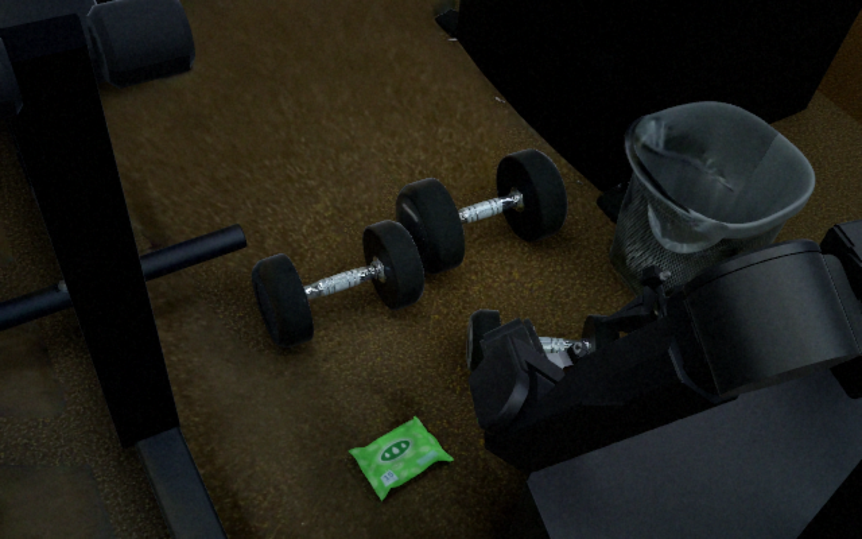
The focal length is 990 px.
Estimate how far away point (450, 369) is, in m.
1.67
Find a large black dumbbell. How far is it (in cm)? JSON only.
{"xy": [424, 214], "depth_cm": 168.9}
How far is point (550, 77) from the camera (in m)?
1.94
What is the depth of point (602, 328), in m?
1.62
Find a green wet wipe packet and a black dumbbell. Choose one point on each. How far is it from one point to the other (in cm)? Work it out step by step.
Green wet wipe packet: pixel (392, 462), depth ≈ 151.6 cm
Black dumbbell: pixel (284, 293), depth ≈ 157.3 cm
Gap across the image ≈ 31.0 cm
Depth gap = 157.3 - 151.6 = 5.7 cm
Total distance = sqrt(gap across the image^2 + depth gap^2) = sqrt(31.0^2 + 5.7^2) = 31.5 cm
